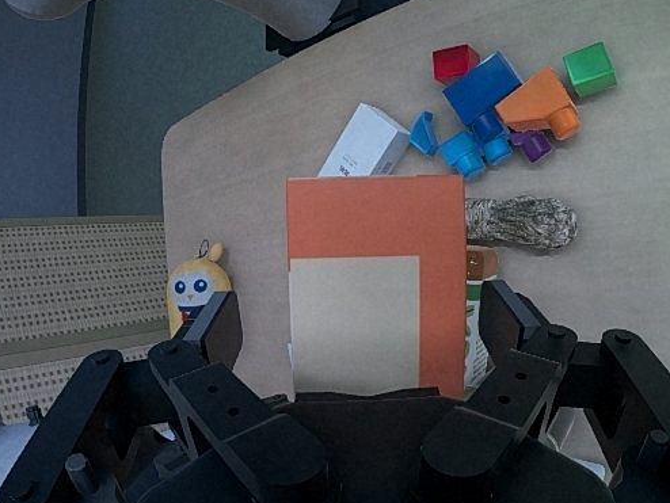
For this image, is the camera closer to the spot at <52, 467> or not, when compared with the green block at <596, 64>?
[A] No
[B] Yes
[B]
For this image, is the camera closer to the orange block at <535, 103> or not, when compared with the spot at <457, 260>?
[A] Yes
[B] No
[B]
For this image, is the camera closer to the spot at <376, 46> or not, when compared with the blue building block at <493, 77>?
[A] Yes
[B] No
[B]
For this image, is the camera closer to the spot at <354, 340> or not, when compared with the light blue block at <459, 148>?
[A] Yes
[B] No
[A]
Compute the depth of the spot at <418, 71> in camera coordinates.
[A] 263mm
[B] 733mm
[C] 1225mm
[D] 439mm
[D]
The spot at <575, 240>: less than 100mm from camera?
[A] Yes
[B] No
[B]
